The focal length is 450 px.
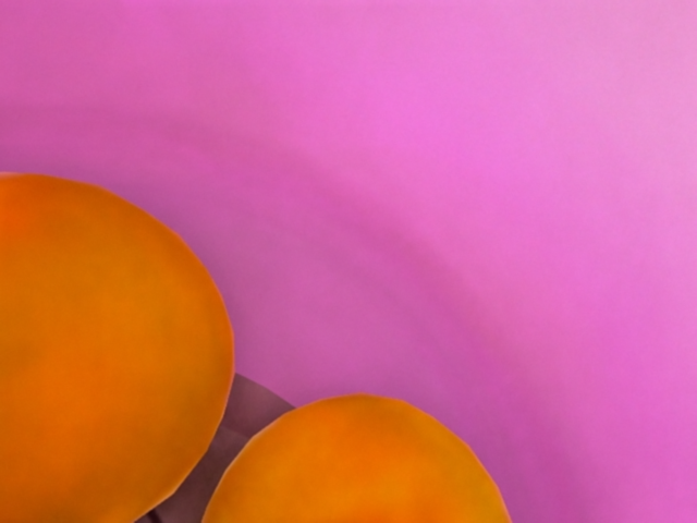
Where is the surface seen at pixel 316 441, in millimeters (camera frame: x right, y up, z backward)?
(-5, -31, -76)

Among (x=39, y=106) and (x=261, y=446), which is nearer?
(x=261, y=446)

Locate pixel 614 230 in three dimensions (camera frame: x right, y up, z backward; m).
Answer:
(0.063, 0.007, -0.106)

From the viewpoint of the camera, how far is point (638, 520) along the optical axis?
0.119 meters

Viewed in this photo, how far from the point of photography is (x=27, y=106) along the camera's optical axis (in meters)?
0.102

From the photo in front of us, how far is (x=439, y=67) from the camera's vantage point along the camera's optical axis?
100 mm

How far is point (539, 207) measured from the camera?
0.112 metres

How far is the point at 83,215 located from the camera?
6.8 cm

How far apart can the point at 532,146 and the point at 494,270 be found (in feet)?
0.116

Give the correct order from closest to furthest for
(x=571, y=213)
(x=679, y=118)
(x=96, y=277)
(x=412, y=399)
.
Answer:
(x=96, y=277) < (x=679, y=118) < (x=571, y=213) < (x=412, y=399)

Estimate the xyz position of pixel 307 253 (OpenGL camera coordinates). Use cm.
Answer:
(-1.2, 0.2, -12.8)

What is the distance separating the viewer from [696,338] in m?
0.105

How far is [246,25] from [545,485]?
0.475ft

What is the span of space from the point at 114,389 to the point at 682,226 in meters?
0.114

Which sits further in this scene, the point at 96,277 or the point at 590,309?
the point at 590,309

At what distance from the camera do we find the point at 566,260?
0.115 metres

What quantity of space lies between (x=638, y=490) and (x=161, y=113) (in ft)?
0.512

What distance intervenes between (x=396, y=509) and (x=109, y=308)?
0.052 m

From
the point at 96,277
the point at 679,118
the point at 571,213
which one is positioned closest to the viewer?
the point at 96,277

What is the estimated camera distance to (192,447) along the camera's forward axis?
76 millimetres

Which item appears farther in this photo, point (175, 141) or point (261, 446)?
point (175, 141)

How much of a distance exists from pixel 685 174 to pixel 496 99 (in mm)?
42

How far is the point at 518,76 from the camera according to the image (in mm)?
96
